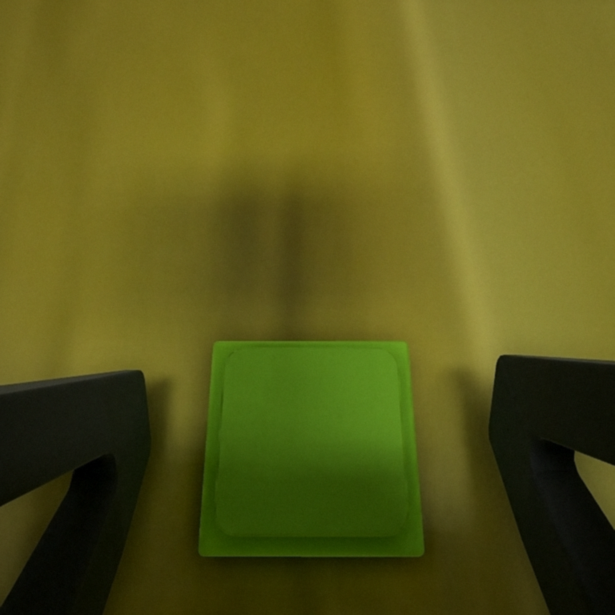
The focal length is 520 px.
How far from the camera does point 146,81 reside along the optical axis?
0.431 ft

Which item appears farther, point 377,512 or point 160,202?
point 160,202

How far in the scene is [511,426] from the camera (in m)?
0.07

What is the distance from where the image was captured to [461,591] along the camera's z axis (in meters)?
0.09

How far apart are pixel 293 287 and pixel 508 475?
0.06 metres

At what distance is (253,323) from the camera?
0.348 feet

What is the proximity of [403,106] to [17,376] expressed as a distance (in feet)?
0.34

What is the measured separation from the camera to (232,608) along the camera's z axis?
8.7 cm

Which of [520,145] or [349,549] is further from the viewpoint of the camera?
[520,145]

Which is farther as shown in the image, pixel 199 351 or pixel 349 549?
pixel 199 351

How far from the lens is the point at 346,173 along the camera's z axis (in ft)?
0.39

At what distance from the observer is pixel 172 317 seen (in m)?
0.11

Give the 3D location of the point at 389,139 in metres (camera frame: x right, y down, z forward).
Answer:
(0.020, -0.040, 0.124)

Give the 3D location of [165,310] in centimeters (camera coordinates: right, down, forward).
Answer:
(-2.9, 0.1, 10.7)

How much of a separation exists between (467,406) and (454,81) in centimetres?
8.2

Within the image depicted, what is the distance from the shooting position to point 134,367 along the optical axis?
10.3 centimetres

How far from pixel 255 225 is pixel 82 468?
6.3 cm
